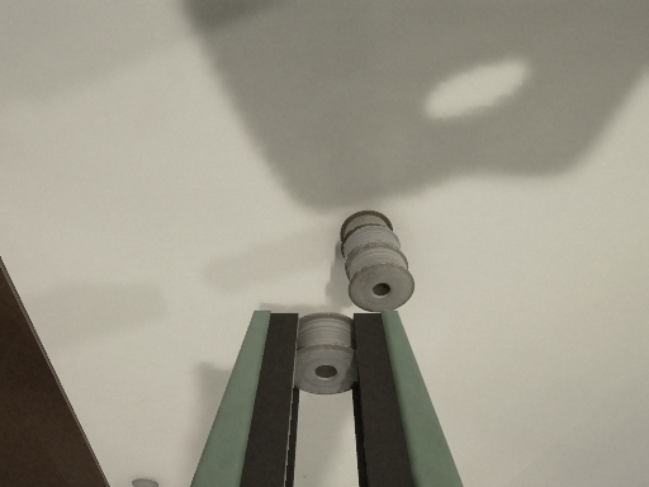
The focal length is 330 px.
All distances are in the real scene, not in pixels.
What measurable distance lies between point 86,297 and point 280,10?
15.3 centimetres

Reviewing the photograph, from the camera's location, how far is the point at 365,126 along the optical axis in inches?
4.51

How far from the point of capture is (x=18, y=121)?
113 mm

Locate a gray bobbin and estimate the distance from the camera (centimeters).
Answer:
(378, 232), 11.9 centimeters

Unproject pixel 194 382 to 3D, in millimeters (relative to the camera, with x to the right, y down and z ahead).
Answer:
(-79, 84, 201)

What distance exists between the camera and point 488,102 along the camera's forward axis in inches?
4.34

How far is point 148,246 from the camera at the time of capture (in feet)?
0.471

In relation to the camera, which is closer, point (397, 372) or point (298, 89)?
point (397, 372)

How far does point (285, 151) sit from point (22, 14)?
0.084 metres

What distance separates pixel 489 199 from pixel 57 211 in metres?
0.173

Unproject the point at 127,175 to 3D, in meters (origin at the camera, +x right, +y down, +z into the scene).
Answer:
(-0.074, -0.026, 0.125)

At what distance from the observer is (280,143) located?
11.8 centimetres

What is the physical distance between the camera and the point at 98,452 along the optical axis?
0.830 feet

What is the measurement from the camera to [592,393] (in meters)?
0.209

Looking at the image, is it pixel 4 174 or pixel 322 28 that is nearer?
pixel 322 28

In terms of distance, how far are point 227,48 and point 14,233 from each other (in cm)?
12.2

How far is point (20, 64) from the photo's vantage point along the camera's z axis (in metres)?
0.104
